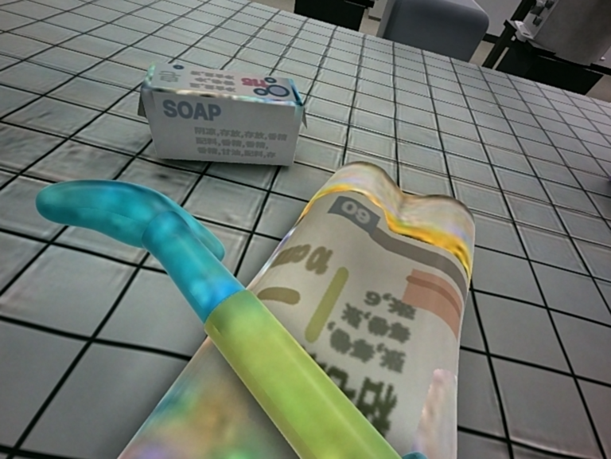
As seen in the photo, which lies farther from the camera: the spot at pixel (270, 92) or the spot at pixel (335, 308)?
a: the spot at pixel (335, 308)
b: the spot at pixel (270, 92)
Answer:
b
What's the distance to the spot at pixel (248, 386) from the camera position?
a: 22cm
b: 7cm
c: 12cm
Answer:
b
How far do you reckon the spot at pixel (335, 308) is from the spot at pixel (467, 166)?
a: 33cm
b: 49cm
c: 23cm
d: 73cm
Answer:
c
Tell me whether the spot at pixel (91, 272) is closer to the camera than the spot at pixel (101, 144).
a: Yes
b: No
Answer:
a
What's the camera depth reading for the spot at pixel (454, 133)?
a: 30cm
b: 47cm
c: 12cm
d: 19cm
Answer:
a
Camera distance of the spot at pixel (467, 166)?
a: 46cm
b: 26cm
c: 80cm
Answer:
b
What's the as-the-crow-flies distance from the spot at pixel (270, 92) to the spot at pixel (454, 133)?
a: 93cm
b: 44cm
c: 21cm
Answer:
c
